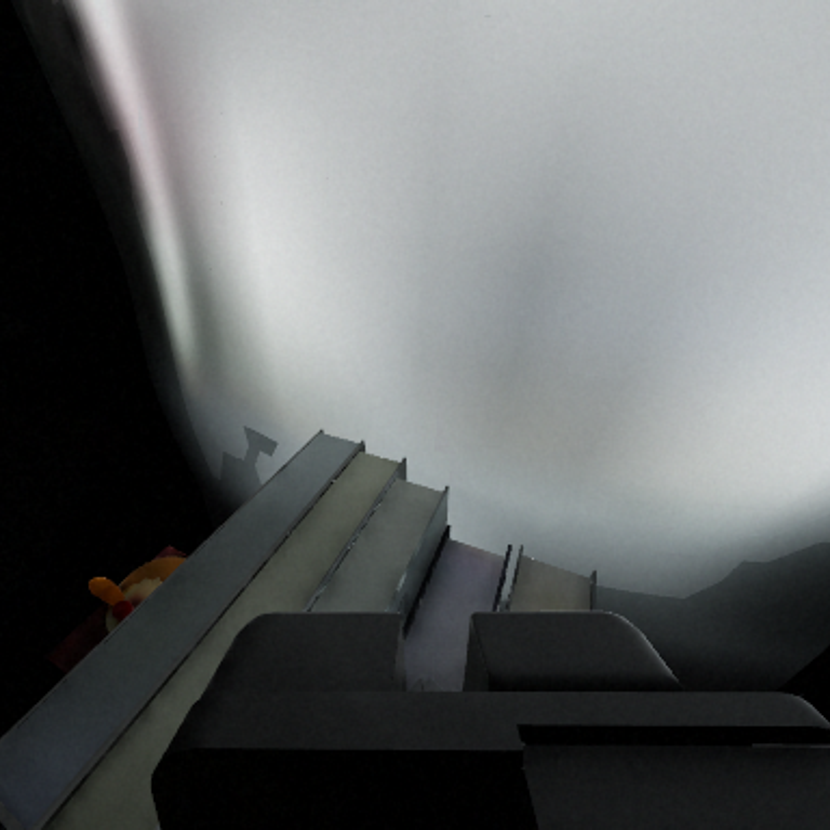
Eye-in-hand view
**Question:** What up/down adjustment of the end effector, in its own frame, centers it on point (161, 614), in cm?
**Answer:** 2.0 centimeters up

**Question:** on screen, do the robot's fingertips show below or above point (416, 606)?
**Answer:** Below

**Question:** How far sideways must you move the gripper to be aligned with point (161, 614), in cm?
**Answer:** 10.2 centimeters to the left

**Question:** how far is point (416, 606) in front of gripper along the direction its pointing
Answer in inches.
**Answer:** 1.3 inches

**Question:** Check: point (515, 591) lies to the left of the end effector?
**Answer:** Nope

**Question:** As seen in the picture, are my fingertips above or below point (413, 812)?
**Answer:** Above

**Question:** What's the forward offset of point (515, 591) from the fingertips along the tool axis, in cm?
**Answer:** 4.0 centimeters

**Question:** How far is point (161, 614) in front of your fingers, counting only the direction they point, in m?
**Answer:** 0.012 meters

